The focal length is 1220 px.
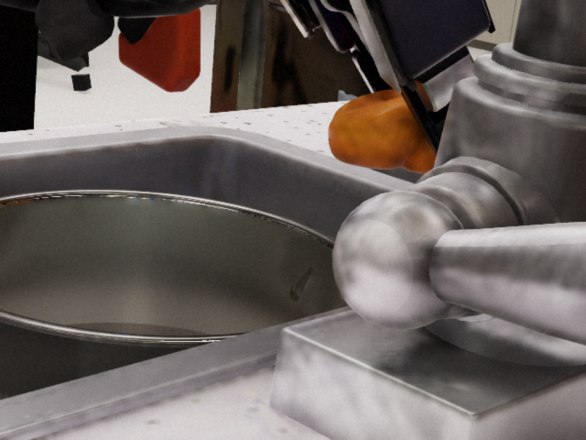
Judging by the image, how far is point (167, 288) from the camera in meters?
0.42

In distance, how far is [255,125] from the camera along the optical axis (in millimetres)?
515

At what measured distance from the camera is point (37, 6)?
11.62 inches

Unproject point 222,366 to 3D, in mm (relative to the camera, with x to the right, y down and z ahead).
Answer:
(-15, 31, 261)

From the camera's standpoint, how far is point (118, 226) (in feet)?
1.35

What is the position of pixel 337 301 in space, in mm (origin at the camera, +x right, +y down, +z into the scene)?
(14, 25, 372)

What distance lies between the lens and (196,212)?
16.19 inches

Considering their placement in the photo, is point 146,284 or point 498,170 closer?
point 498,170

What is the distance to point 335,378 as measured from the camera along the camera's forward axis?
238mm

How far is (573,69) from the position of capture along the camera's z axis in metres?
0.23

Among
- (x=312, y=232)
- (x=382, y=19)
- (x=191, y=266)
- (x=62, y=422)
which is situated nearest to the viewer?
(x=62, y=422)

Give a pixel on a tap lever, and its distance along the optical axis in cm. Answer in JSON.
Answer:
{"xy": [397, 250], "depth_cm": 21.0}

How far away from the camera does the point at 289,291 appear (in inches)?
15.66

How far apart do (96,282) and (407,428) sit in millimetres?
207

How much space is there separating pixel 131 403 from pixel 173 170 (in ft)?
0.76

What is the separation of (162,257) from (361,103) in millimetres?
95

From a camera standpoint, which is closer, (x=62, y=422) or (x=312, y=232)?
(x=62, y=422)

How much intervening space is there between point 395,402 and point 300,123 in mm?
311
